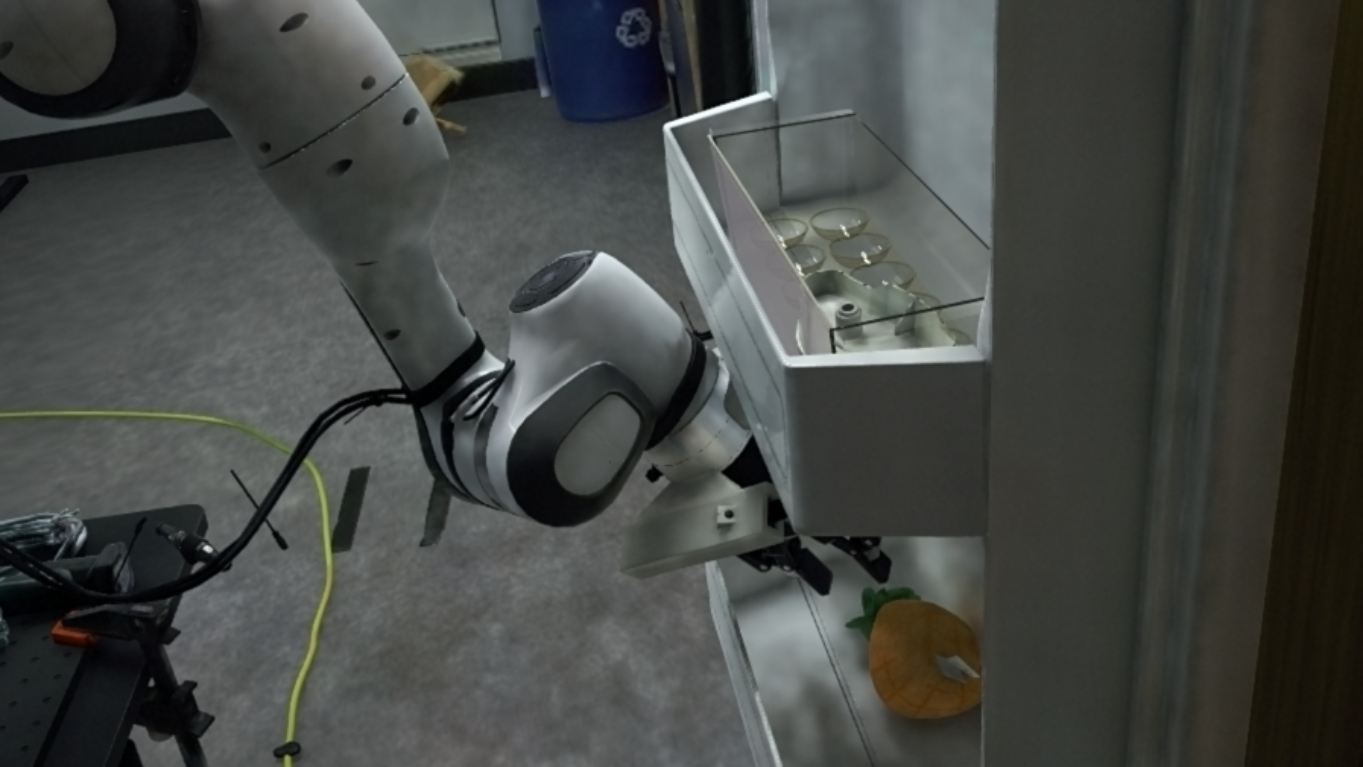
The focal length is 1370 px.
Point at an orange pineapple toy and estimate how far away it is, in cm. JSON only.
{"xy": [910, 647], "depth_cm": 96.2}
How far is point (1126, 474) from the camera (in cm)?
62.0
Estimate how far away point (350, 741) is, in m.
2.350
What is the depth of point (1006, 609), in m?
0.651
